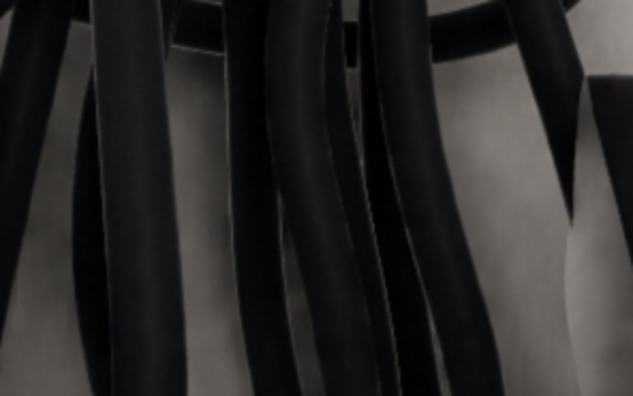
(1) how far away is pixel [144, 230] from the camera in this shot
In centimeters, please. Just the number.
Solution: 9.3
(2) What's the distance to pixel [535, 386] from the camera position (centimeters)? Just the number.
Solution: 13.9
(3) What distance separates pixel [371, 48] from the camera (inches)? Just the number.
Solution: 5.1
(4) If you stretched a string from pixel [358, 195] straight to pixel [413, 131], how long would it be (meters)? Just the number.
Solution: 0.009
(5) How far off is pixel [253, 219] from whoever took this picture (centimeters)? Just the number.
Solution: 13.5
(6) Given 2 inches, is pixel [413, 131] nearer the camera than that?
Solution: no
